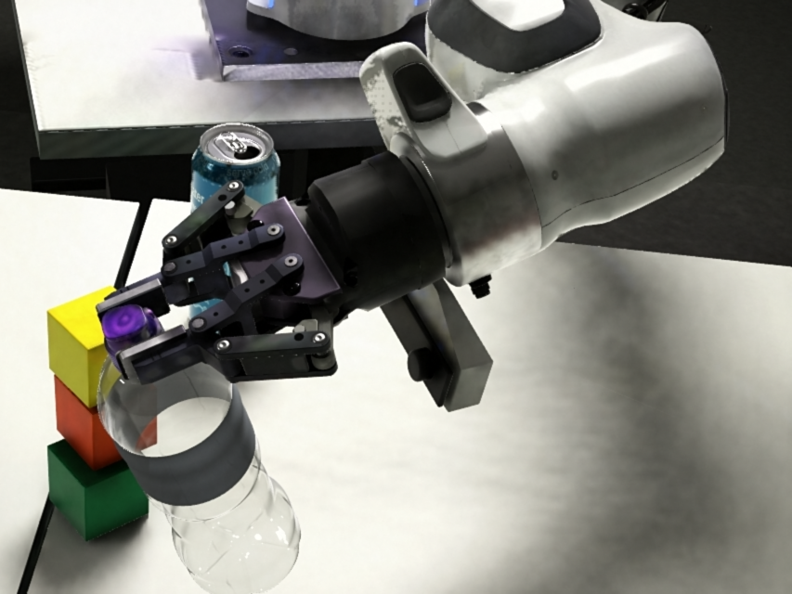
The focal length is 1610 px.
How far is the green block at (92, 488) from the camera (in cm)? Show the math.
Actual span ≈ 7.0 cm
Edges: (63, 439), (116, 528)
Span in pixels = √((116 − 63)² + (528 − 439)²) = 104 px
Distance from the camera = focal length × actual span / span in pixels = 1610 × 7.0 / 104 = 108.4 cm
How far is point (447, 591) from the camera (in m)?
1.067
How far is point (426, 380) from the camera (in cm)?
88.8
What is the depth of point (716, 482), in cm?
116.9
